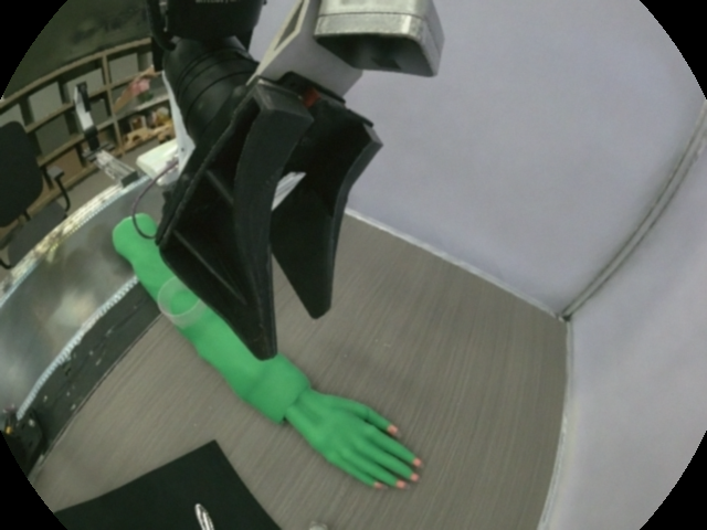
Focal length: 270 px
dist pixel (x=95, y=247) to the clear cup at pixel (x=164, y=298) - 0.361 meters
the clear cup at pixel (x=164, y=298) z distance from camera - 0.319 meters
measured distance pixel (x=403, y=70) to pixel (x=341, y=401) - 0.337 meters
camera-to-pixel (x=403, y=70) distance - 0.092 meters
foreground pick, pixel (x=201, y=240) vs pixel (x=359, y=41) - Pixel (x=359, y=41)
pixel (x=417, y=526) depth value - 0.220 meters
